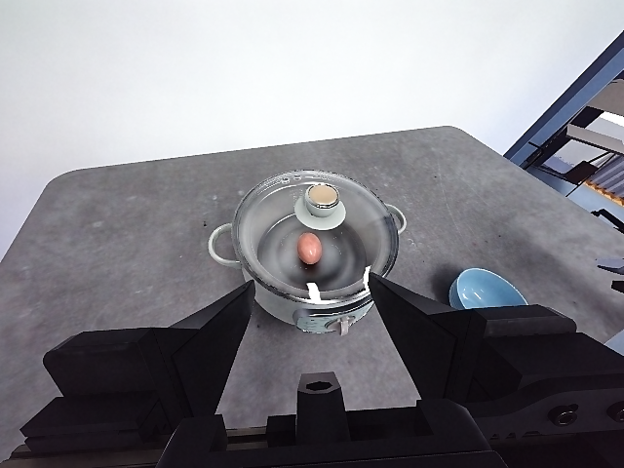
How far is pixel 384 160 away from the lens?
2.120 feet

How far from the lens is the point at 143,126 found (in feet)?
1.581

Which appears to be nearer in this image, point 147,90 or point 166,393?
point 166,393

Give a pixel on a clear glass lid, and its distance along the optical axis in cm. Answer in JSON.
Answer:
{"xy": [300, 214], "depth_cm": 25.2}

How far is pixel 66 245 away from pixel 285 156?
0.528 m

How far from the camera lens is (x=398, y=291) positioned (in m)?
0.101

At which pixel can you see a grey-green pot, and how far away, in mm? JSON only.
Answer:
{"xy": [344, 310], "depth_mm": 230}

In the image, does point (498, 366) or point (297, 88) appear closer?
point (498, 366)

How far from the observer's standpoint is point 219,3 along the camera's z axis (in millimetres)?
378

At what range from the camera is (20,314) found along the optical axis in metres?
0.302

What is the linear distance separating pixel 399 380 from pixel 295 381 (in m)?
0.157

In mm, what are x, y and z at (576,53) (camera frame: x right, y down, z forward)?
(1109, -758, 810)

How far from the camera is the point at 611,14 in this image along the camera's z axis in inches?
28.48

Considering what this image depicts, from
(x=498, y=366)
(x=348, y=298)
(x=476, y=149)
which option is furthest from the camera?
(x=476, y=149)

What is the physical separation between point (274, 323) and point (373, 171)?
514 mm

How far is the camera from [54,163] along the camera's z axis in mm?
475

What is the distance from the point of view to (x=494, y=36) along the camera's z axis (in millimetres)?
628

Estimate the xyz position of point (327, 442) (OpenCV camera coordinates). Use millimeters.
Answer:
(2, 34, 31)

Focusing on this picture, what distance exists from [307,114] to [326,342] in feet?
2.046
